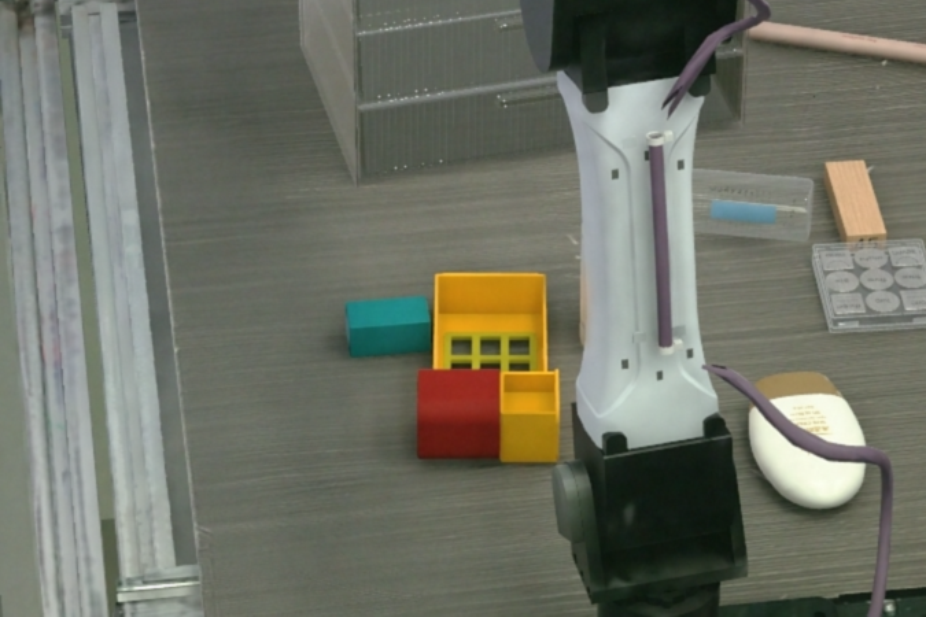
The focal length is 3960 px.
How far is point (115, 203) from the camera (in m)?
2.43
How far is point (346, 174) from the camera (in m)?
2.41
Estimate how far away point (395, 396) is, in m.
2.24
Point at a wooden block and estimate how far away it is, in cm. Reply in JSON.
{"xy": [853, 181], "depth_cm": 237.9}
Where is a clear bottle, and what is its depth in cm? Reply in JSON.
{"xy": [764, 218], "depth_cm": 233.4}
